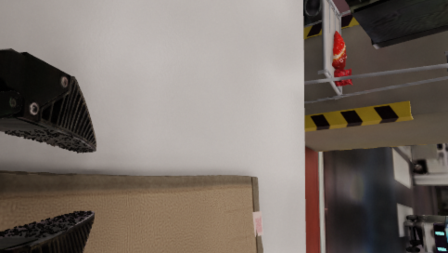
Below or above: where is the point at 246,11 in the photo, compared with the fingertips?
Above

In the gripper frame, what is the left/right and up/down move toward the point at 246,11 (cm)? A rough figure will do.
Right: 9 cm and up: 22 cm

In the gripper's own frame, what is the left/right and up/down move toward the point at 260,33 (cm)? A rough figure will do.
Right: 11 cm and up: 21 cm

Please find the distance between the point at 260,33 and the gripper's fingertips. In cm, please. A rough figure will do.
36 cm

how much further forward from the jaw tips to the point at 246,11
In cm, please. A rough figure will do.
24 cm

